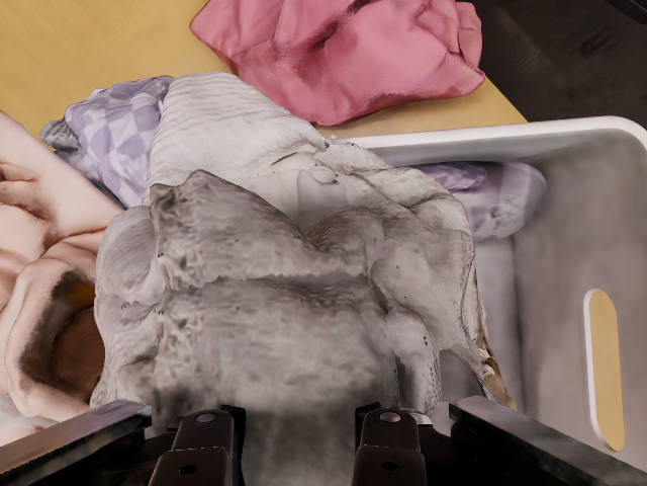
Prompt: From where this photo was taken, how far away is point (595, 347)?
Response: 0.40 metres.

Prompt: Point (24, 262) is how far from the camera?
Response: The depth is 0.23 metres.

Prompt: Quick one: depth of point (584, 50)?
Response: 1.13 metres.

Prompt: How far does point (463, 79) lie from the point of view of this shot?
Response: Depth: 0.35 metres.

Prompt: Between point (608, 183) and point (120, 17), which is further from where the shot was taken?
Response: The farther one is point (120, 17).

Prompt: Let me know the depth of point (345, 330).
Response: About 0.12 metres.

